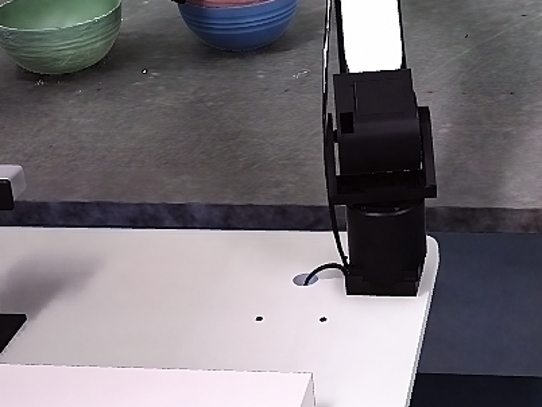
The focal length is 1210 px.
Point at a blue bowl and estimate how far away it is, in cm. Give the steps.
Location: (251, 37)
Opposite edges: (191, 31), (295, 12)
Size in the image = √((295 - 191)² + (31 - 12)²) = 106 px
True size ≈ 12.2 cm
Distance = focal length × true size / size in the image = 1210 × 12.2 / 106 = 139.3 cm
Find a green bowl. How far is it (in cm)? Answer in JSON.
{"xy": [47, 38], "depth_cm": 132.5}
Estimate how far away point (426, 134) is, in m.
0.91
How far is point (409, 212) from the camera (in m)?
0.90
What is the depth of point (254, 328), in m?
0.89
